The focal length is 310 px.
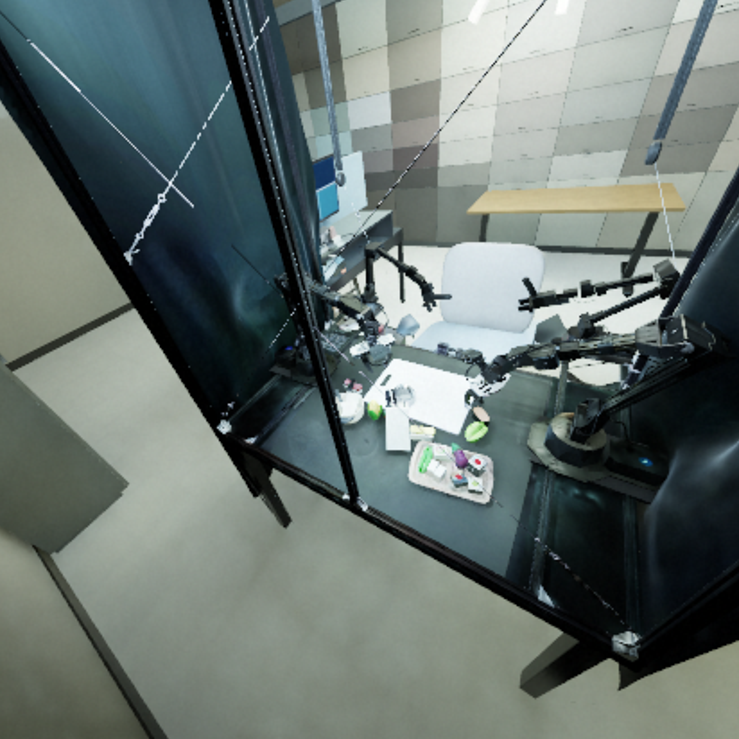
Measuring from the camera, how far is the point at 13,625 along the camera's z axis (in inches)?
36.08

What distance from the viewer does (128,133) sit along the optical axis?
0.662m

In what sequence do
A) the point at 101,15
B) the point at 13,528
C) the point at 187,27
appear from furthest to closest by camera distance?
the point at 13,528 > the point at 187,27 > the point at 101,15

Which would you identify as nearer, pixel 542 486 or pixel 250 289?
pixel 542 486

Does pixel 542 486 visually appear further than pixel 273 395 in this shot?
No

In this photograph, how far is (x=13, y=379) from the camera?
1.221 m

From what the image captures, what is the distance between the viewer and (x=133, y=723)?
103.0 cm

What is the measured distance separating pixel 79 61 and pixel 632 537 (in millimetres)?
1609

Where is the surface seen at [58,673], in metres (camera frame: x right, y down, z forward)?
(-0.979, 0.937, 0.915)

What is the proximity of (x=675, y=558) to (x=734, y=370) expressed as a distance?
1.373 ft

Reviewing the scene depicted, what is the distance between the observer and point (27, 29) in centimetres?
48.2

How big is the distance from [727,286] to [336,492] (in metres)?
1.001

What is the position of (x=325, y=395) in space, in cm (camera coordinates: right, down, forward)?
(-9.5, 4.6, 60.0)

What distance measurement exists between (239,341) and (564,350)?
1018mm

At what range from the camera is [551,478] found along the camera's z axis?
91.9 cm

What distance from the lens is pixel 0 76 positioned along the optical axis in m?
0.475

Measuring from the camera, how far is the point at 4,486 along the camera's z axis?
4.238ft
